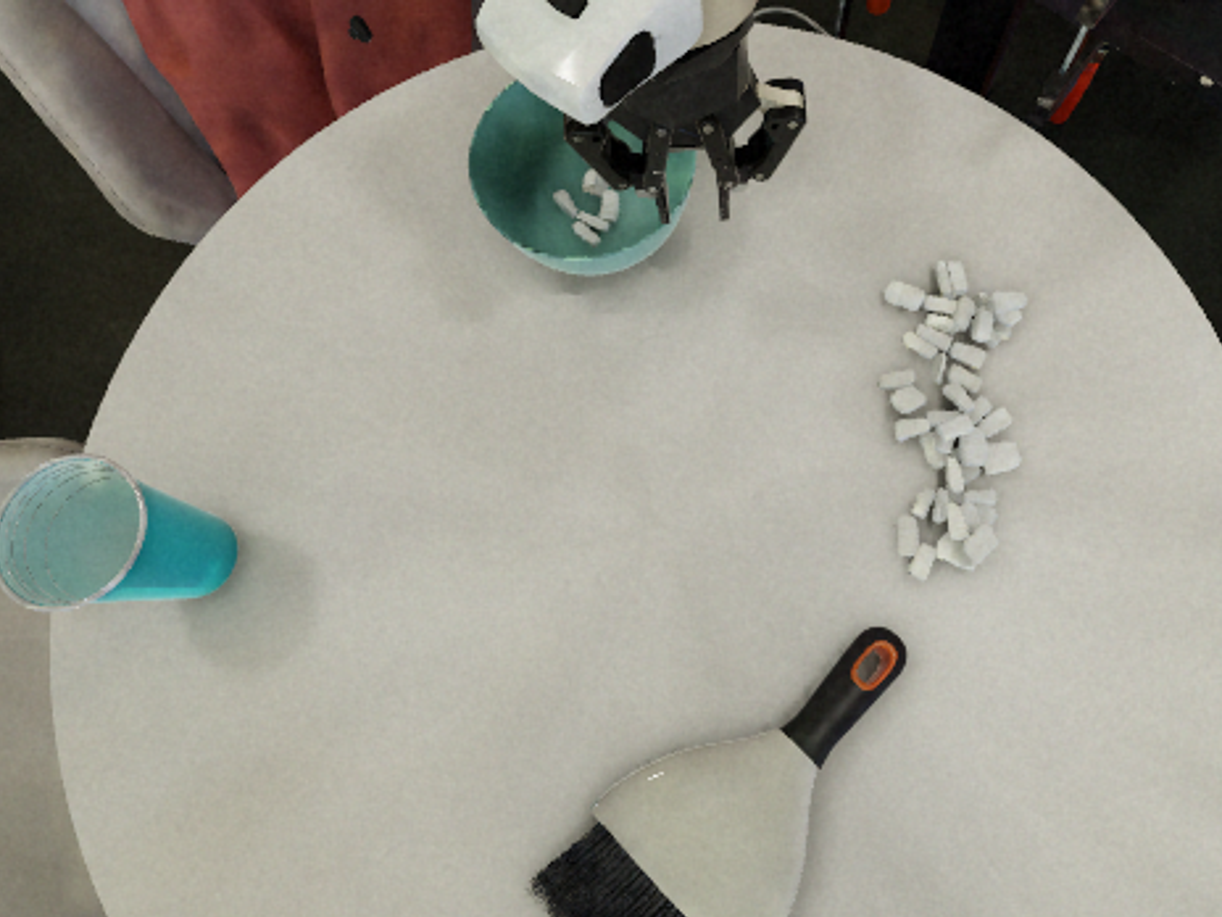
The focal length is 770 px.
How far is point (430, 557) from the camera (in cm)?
57.7
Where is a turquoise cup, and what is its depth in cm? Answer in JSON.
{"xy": [67, 533], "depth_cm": 51.0}
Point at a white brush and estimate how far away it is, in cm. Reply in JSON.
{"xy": [686, 878], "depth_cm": 49.4}
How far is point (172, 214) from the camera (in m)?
0.802
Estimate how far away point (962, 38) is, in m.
0.783
